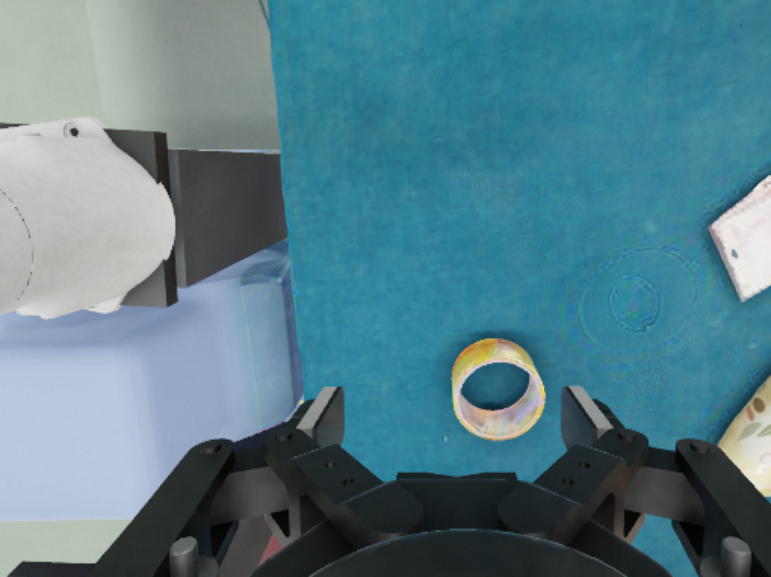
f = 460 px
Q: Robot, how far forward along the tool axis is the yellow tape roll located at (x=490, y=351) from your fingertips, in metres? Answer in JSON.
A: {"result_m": 0.262}
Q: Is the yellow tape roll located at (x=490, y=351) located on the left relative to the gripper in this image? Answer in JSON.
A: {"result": false}
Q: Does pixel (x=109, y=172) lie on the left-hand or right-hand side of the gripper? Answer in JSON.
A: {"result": "left"}
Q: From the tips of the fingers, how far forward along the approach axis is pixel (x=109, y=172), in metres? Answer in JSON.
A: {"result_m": 0.219}
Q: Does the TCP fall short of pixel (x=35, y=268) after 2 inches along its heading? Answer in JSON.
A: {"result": true}
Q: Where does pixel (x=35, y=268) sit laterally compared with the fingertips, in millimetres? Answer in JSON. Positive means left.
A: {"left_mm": 282}
